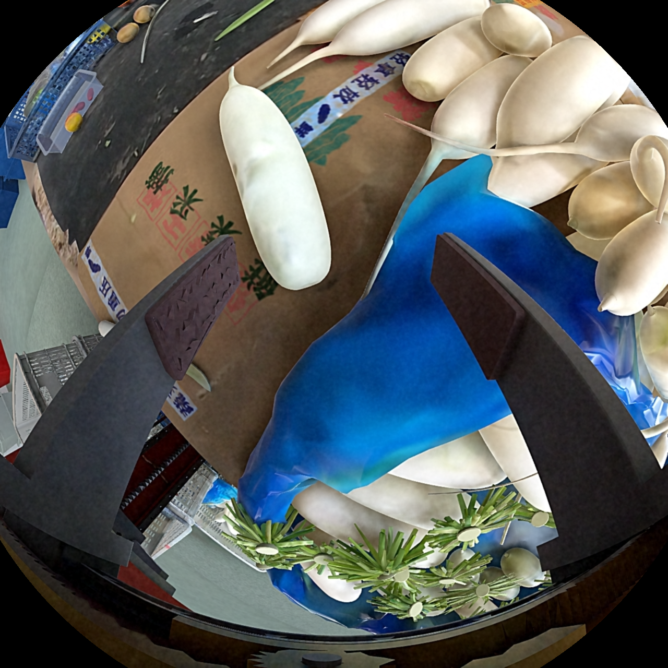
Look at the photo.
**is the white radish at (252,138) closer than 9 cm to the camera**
no

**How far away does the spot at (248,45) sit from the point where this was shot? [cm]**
20.0 cm

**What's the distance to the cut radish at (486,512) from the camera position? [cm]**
16.9 cm

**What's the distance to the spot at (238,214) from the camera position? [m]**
0.240 m

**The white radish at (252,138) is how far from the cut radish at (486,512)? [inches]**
14.2 in

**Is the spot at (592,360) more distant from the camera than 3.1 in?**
yes

